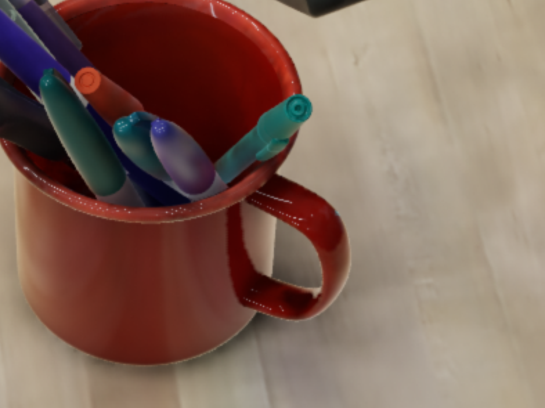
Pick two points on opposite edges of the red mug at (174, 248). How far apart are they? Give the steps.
Real span ~ 10.4 cm
Edge pixels: (16, 254), (349, 242)
Span in the image = sqrt((349 - 16)**2 + (254 - 242)**2) = 333 px
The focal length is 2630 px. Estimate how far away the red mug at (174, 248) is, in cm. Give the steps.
Distance from the camera = focal length * real span / span in the image = 2630 * 10.4 / 333 = 82.1 cm
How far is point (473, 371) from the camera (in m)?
0.804
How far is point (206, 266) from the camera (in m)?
0.765
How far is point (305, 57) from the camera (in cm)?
89.0
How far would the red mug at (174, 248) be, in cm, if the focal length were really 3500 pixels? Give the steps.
Distance from the camera = focal length * real span / span in the image = 3500 * 10.4 / 333 = 109.3 cm
